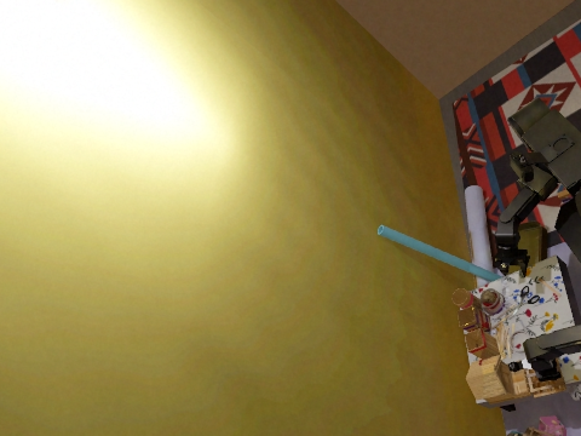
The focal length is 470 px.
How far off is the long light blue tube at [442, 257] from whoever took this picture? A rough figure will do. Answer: 1.8m.
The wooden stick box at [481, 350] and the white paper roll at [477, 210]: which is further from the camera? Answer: The white paper roll.
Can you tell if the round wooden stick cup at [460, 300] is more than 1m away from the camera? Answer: Yes.
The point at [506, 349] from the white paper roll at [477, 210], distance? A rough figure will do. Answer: 0.8m.
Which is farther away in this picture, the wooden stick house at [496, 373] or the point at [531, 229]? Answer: The point at [531, 229].
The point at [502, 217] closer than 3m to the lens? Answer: Yes.
